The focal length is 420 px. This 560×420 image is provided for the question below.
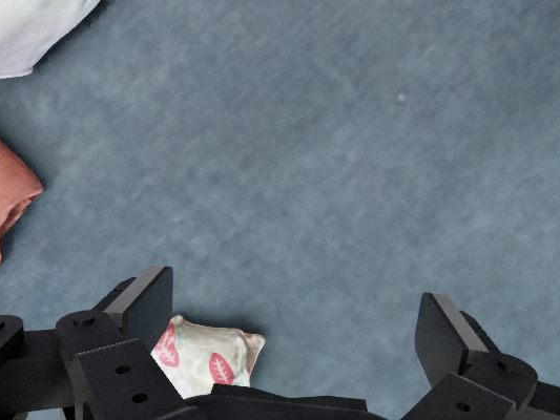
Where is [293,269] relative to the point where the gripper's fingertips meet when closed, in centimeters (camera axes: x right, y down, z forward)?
(0.3, 0.4, 10.2)

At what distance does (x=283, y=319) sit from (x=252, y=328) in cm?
2.0

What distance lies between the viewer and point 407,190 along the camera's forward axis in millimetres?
237

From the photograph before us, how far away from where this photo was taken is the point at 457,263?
9.70 inches

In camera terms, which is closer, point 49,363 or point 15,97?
point 49,363

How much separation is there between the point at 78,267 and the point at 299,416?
0.731 feet

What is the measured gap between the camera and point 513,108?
22.3 centimetres

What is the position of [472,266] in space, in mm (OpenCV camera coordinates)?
(113, 33, 246)

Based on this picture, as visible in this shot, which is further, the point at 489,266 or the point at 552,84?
the point at 489,266

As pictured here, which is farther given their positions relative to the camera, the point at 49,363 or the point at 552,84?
the point at 552,84

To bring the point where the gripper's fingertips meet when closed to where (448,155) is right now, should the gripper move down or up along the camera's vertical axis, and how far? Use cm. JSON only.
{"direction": "up", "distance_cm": 6.1}

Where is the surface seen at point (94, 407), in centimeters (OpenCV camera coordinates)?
(-3.1, 3.3, 7.1)

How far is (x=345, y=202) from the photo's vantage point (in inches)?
9.47

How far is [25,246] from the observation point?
0.849ft

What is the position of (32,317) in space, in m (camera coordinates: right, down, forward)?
(-0.159, 0.069, 0.271)

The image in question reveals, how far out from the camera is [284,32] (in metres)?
0.22

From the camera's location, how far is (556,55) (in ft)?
0.70

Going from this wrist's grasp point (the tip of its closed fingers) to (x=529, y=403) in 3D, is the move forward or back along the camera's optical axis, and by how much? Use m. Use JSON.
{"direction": "back", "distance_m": 0.059}

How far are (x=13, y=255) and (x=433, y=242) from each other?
0.832 feet

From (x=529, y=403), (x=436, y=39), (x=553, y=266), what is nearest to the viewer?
(x=529, y=403)

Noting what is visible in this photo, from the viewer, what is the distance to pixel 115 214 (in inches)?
9.85

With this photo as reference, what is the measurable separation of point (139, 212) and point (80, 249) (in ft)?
0.15

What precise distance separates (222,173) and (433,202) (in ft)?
0.40

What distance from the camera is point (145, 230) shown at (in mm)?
252

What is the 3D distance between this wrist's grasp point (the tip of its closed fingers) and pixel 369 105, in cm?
12.3

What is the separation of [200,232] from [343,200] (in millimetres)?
86

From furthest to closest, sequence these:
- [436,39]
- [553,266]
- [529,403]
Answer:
[553,266] → [436,39] → [529,403]
